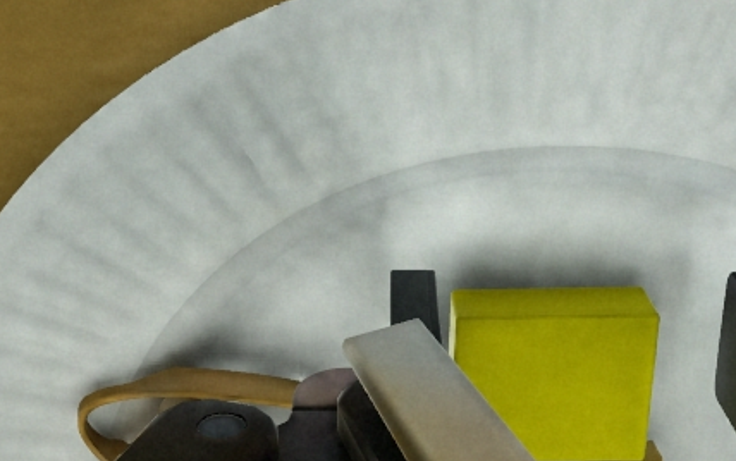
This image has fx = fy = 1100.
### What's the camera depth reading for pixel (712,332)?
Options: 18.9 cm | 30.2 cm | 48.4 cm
18.9 cm

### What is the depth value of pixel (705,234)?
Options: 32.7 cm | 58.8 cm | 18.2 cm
18.2 cm

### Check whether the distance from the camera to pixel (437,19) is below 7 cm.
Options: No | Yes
No

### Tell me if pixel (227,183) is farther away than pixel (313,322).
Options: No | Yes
No

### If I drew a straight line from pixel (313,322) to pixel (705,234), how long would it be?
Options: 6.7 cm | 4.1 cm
6.7 cm

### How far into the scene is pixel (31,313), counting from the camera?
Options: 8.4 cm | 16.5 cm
16.5 cm

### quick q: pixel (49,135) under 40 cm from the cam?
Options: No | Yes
Yes

